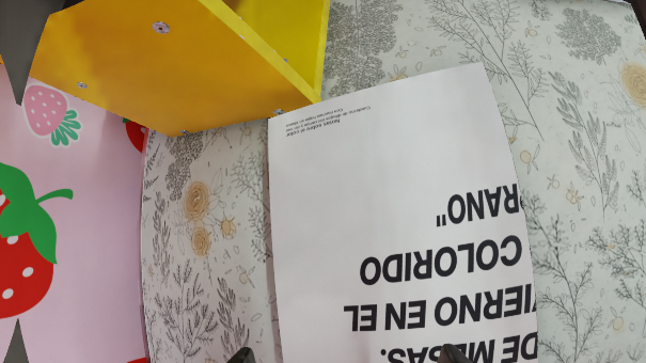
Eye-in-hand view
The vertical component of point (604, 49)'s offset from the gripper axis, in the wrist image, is 13 cm up.
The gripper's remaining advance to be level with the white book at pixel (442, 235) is 7 cm.
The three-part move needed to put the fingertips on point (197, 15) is 8 cm to the left, 12 cm up and 9 cm forward.
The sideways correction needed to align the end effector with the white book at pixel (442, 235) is 5 cm to the right.
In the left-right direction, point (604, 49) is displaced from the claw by 21 cm to the right.
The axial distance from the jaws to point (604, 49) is 13 cm.
